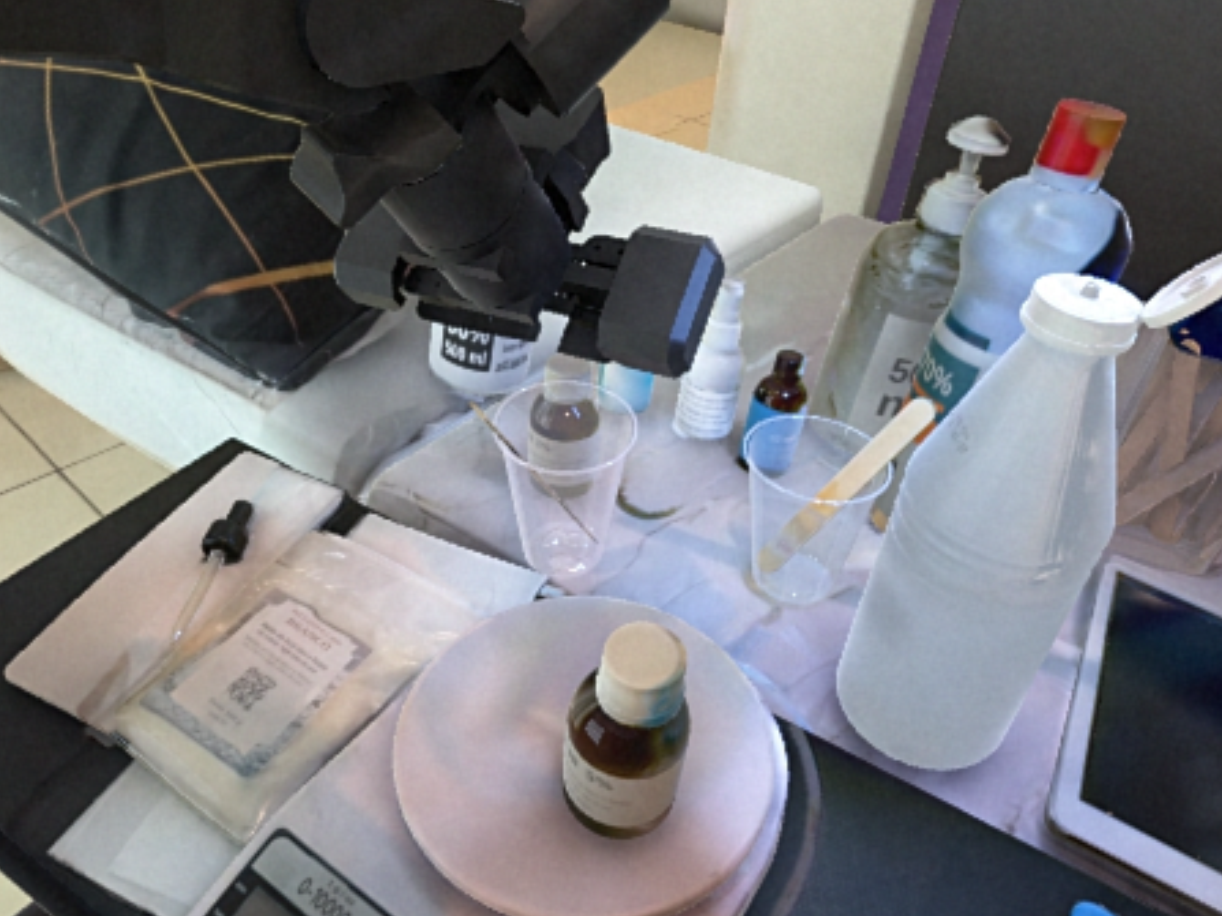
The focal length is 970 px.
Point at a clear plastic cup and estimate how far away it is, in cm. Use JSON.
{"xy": [802, 458], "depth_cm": 52.8}
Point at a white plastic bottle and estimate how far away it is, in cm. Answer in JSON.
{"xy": [1004, 550], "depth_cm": 35.6}
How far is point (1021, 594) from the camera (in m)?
0.367
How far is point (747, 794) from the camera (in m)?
0.361
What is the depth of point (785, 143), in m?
2.183
